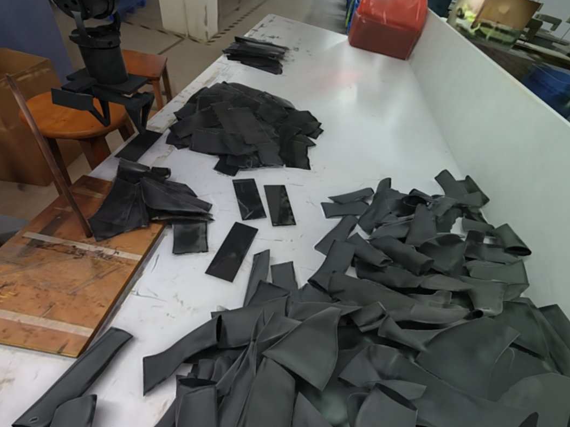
Q1. What distance is the dark grey sleeve @ 174,356 from the camera at? Roughly is fine. Use a full sentence.
A1. In this image, the depth of the dark grey sleeve @ 174,356 is roughly 32 cm.

Q2. the surface at 111,219 vs the flat black strip @ 137,146, which is further away
Use a full sentence.
A2. In this photo, of the surface at 111,219 and the flat black strip @ 137,146, the more distant one is the flat black strip @ 137,146.

Q3. How far from the camera would you say the wooden board @ 52,257 is? Roughly is fine. Use a full sentence.
A3. Measured from the camera, the wooden board @ 52,257 is 40 cm away.

